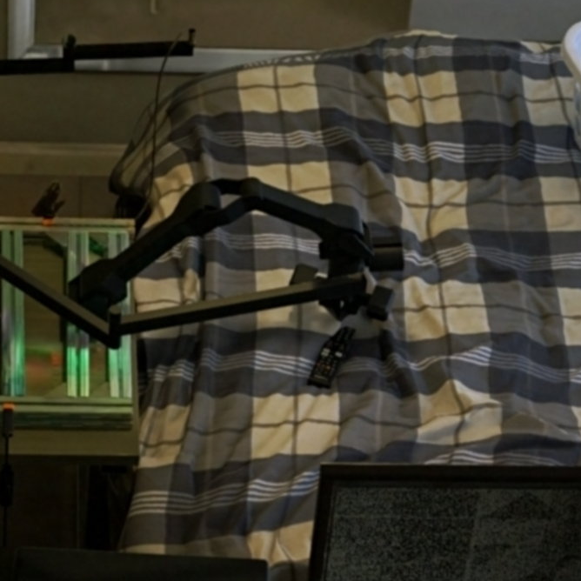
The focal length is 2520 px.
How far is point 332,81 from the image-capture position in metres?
5.087

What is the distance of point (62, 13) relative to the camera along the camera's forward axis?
5.718 meters

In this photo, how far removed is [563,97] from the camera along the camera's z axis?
511.2 cm

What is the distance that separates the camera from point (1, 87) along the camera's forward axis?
571.5cm

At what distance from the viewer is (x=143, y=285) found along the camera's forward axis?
4.629 m

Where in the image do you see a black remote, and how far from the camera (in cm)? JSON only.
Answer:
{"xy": [325, 357], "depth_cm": 450.8}

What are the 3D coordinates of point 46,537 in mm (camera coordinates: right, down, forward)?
(-492, 497, 5071)

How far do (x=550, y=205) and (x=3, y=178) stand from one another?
60.51 inches

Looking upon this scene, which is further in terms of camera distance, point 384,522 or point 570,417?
point 570,417

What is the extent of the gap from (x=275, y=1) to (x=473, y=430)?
173.8cm

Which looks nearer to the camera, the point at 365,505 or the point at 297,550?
the point at 365,505

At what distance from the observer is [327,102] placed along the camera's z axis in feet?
16.502

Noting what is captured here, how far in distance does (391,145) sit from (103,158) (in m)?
1.101

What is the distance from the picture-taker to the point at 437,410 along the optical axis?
14.506 feet

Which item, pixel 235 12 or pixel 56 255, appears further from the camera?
pixel 235 12

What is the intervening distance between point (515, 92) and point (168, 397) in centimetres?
110.5

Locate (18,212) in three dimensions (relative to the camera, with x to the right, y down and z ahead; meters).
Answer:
(-0.625, -0.179, 5.780)

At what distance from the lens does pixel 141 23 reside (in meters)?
5.711
